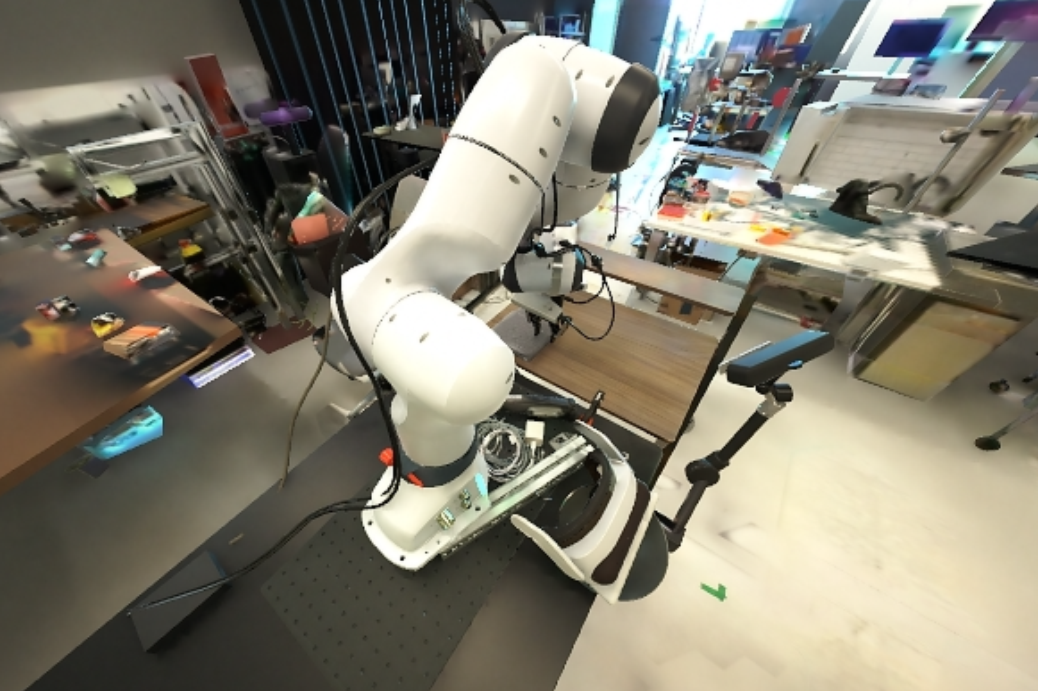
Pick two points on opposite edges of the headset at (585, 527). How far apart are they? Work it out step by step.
Real span ≈ 19.7 cm
Endpoints: (559, 567), (628, 462)
Span in the image = √((628 - 559)² + (567 - 462)²) = 126 px
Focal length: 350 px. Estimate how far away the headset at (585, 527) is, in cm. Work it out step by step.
Distance from the camera = focal length · real span / span in the image = 350 · 19.7 / 126 = 54.7 cm
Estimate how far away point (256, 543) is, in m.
0.63
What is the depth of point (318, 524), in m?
0.65
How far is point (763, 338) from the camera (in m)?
2.10
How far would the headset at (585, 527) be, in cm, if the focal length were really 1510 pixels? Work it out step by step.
Distance from the camera = focal length · real span / span in the image = 1510 · 19.7 / 126 = 236.1 cm
